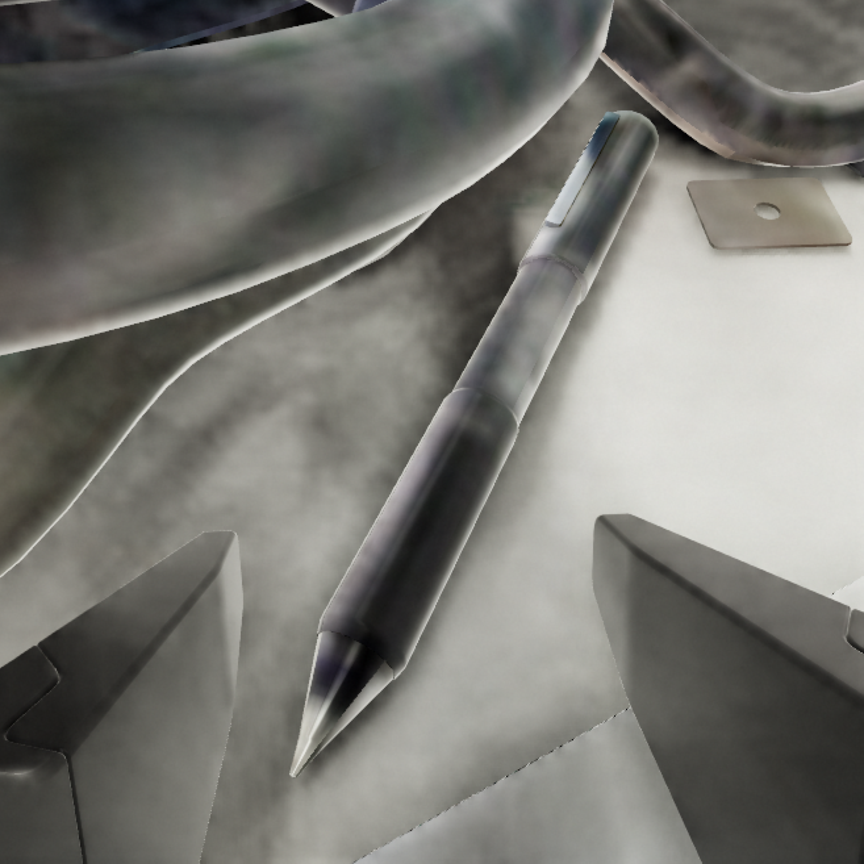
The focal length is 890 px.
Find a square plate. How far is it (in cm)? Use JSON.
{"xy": [809, 222], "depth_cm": 17.3}
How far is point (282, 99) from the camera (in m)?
0.058
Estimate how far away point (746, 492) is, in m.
0.136
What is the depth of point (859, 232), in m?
0.173
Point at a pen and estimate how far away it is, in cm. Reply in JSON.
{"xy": [526, 339], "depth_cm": 14.1}
